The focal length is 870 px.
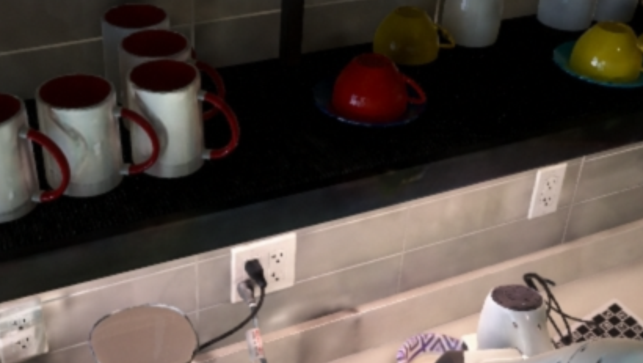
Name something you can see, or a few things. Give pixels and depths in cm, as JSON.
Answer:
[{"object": "white cup", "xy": [463, 5], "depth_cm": 126.4}]

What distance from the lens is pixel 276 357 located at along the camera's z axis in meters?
1.58

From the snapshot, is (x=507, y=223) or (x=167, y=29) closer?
(x=167, y=29)

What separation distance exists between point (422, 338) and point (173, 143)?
2.935 ft

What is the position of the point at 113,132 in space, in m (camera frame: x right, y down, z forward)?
(-0.217, -0.051, 0.903)

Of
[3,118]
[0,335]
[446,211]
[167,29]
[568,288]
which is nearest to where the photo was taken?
[3,118]

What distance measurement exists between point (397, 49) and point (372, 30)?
11.2 centimetres

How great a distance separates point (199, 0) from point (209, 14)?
0.03 m

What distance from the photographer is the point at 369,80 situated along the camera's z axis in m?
1.06

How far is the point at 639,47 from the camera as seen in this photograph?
119.9 centimetres

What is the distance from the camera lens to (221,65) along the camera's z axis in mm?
1226

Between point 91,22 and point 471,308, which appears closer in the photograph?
point 91,22

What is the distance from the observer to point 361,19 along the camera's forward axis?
51.13 inches

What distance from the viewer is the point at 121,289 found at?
4.446 ft

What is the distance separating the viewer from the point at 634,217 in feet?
6.29

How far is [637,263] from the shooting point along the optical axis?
1.97 meters

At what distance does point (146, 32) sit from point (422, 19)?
0.40 meters

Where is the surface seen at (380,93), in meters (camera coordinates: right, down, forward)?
(0.071, -0.106, 1.057)
